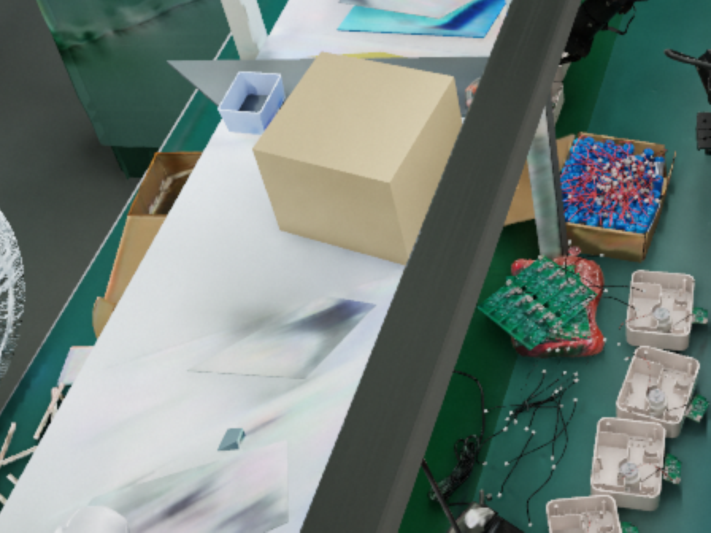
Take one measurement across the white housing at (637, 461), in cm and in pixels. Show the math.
Actual size ≈ 13.2 cm
Edges: (631, 509), (642, 422)
Size in pixels = √((642 − 631)² + (509 − 422)²) = 88 px
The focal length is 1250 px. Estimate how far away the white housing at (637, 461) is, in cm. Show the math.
Distance = focal length × actual size ÷ size in pixels = 1250 × 13.2 ÷ 88 = 187.5 cm
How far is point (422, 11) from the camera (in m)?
1.89
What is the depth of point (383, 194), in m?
1.49
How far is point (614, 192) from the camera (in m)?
2.08
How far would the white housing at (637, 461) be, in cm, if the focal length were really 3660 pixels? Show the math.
Distance = focal length × actual size ÷ size in pixels = 3660 × 13.2 ÷ 88 = 549.0 cm
